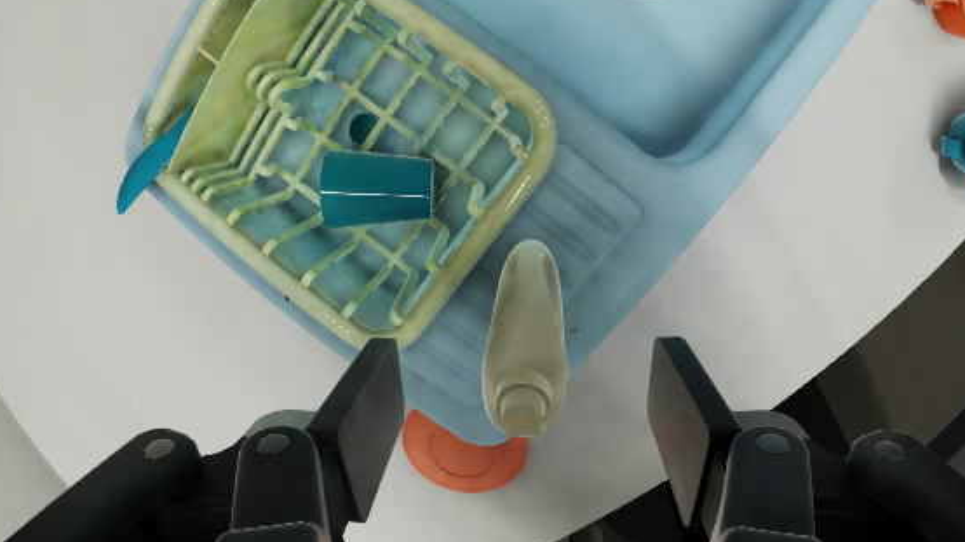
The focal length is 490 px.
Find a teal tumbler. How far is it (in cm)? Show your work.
Pixel: (399, 187)
Edges: (377, 153), (377, 224)
Span in pixels = 224 - 153 = 71 px
Physical span ~ 3.5 cm
Depth = focal length * physical span / span in pixels = 490 * 3.5 / 71 = 24.2 cm
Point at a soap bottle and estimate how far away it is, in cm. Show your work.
Pixel: (535, 345)
Edges: (487, 337), (563, 337)
Span in pixels = 563 - 487 = 76 px
Physical span ~ 2.4 cm
Depth = focal length * physical span / span in pixels = 490 * 2.4 / 76 = 15.5 cm
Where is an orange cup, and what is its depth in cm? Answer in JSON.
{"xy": [953, 2], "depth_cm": 22.2}
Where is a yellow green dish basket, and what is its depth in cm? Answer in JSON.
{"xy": [256, 28], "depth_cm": 18.8}
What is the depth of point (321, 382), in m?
0.347
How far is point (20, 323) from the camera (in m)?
0.345
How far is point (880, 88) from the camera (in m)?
0.276
